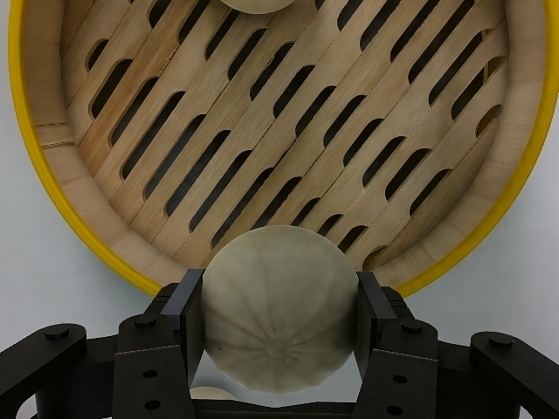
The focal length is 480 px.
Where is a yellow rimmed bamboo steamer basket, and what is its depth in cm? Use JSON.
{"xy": [121, 225], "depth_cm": 23.6}
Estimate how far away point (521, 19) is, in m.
0.203
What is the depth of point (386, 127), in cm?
22.7
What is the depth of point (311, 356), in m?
0.131
